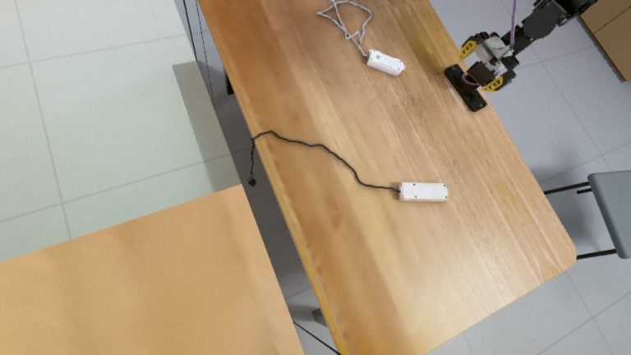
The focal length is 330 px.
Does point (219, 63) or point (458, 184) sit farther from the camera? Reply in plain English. I'd go with point (219, 63).
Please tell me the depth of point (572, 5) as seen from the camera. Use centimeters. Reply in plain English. Point (572, 5) sits about 69.7 cm away.
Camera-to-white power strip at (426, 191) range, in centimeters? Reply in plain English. The camera is 104.3 cm from the white power strip at (426, 191).
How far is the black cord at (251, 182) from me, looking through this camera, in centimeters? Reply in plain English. Its depth is about 144.3 cm.
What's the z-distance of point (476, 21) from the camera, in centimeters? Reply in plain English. Looks like 247.3 cm.
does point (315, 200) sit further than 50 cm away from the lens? yes
